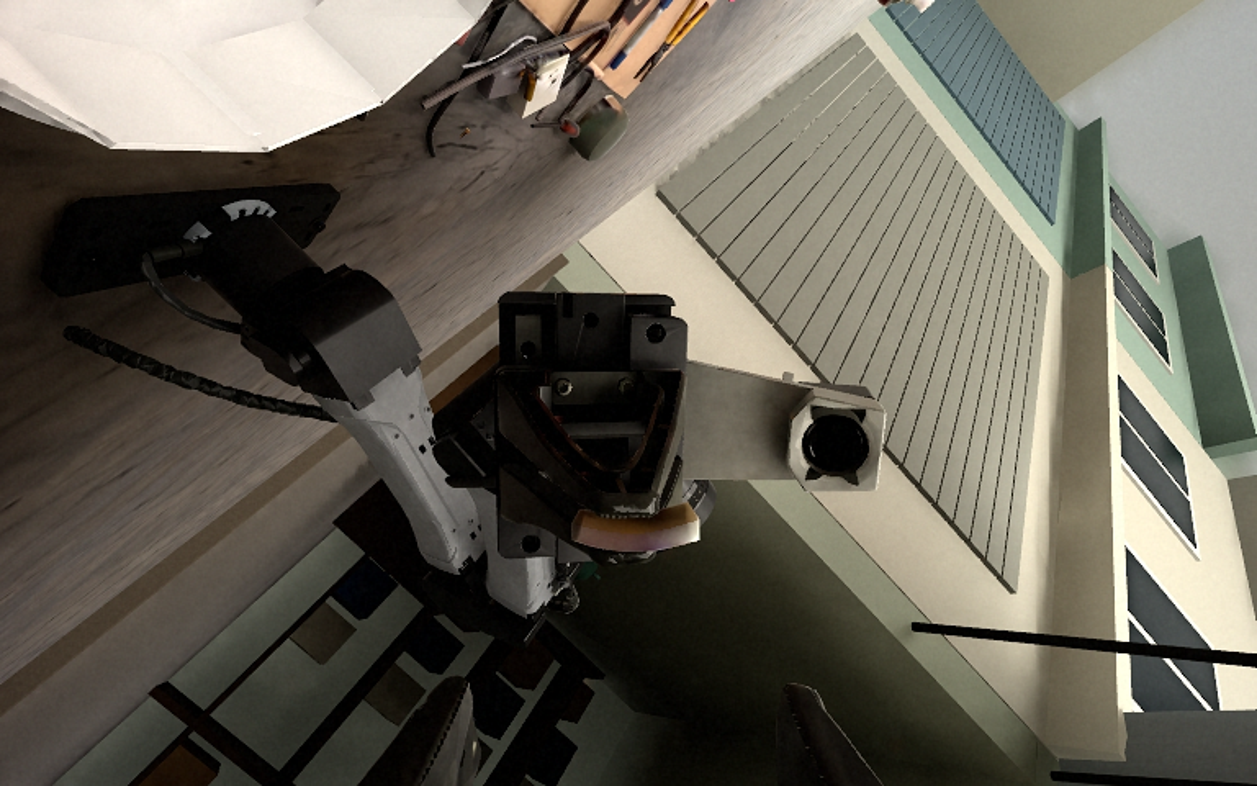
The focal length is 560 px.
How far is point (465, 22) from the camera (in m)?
0.133
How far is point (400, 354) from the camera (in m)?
0.403
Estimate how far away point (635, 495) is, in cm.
12.3
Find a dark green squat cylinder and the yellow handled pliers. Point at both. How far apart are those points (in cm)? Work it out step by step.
Dark green squat cylinder: pixel (596, 126), depth ≈ 85.6 cm
Yellow handled pliers: pixel (675, 31), depth ≈ 82.6 cm
Difference across the image ≈ 17.3 cm
Depth difference = 85.6 - 82.6 = 3.0 cm
Distance = √(difference across the image² + depth difference²) = √(17.3² + 3.0²) = 17.6 cm
